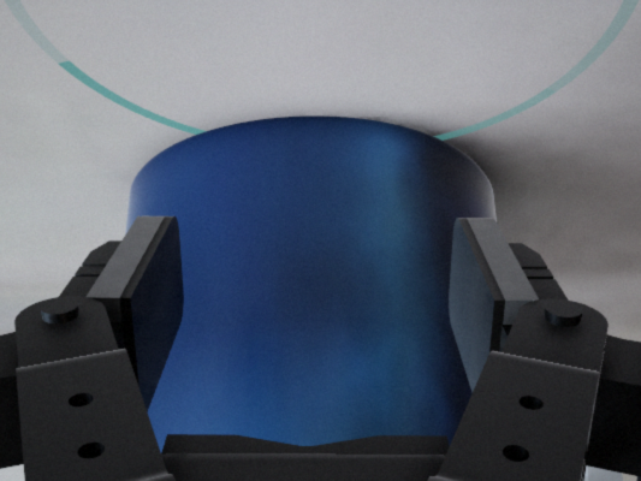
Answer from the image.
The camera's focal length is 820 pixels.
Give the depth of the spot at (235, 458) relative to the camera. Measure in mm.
about 85 mm
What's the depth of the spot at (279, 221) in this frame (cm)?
about 18.4 cm
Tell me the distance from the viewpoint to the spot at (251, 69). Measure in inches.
about 7.0 in
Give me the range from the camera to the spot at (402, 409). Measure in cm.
about 17.1 cm
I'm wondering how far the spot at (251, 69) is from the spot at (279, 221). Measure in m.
about 0.034 m
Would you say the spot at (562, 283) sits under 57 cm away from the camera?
yes
